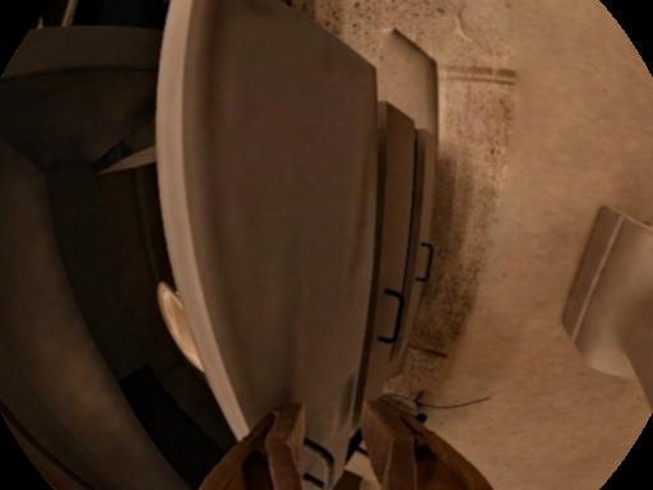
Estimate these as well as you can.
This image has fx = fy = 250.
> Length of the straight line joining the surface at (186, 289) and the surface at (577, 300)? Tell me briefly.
Close to 0.827 m.
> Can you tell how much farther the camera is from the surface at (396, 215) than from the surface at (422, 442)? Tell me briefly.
Something like 0.257 m.
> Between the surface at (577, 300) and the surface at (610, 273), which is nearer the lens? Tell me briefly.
The surface at (610, 273).
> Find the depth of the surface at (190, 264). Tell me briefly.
It's 0.067 m away.
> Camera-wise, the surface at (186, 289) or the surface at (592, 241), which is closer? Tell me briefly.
The surface at (186, 289) is the nearer one.
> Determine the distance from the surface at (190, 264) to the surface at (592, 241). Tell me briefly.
~0.824 m
